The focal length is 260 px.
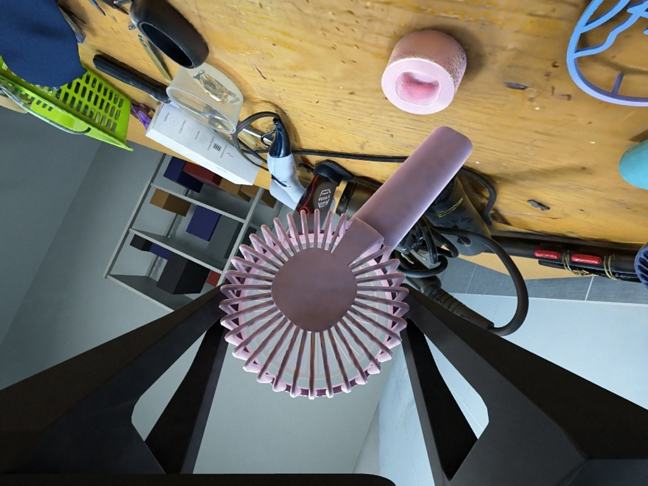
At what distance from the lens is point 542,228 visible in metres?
0.299

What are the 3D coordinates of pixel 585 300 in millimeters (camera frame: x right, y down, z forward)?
(419, 93, 423)

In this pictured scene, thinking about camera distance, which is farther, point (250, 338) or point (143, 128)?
point (143, 128)

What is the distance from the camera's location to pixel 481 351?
0.061 metres

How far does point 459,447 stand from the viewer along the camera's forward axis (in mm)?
81

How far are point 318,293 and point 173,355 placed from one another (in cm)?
4.5

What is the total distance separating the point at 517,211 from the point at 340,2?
0.261 m

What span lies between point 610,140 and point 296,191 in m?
0.338

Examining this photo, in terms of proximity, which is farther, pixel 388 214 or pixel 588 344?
pixel 588 344

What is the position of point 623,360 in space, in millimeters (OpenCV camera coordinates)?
(373, 146, 327)

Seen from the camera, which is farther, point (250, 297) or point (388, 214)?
point (388, 214)

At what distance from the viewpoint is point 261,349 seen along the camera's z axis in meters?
0.084

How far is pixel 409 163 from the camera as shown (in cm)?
12.6

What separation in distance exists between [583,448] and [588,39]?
158 mm

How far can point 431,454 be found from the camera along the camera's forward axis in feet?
0.276

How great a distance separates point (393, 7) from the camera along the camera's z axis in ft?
0.431

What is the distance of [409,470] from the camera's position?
878 mm
